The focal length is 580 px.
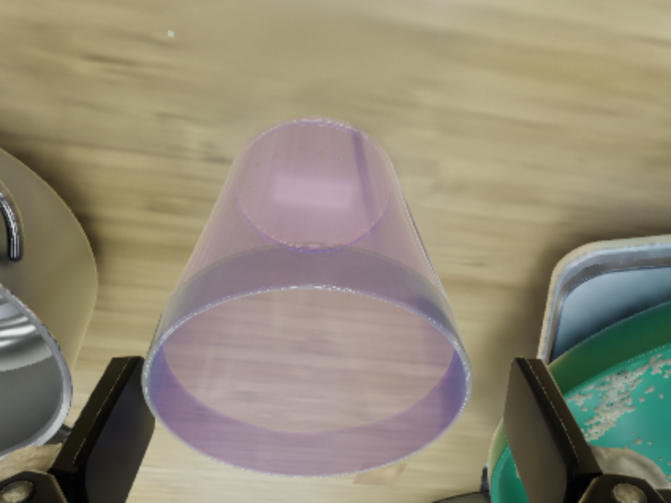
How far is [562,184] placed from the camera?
0.20 meters

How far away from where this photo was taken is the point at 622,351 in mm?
182

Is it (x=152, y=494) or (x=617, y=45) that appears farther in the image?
(x=152, y=494)

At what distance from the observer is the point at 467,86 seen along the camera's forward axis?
0.17 metres

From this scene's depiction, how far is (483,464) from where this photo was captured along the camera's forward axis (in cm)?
32.1

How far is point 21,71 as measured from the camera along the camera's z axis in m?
0.17

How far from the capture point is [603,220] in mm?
206

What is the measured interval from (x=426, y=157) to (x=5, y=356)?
18.2 centimetres

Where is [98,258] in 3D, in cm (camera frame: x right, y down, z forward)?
(-8.7, 0.3, 21.5)

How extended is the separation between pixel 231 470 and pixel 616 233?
0.23 meters

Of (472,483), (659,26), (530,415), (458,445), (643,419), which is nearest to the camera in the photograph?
(530,415)

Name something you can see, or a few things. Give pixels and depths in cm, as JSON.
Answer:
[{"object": "green plate", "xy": [617, 355], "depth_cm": 18.3}, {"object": "pink cup", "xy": [304, 363], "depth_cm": 18.0}, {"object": "grains", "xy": [616, 381], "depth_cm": 22.3}]

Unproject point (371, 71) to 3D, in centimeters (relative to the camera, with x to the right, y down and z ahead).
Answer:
(1.0, -5.2, 16.8)

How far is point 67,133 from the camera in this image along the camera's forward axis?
0.18 metres

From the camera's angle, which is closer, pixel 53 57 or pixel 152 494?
pixel 53 57

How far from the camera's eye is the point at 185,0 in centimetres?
15.4

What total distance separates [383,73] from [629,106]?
0.250 feet

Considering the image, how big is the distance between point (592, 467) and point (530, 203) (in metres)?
0.12
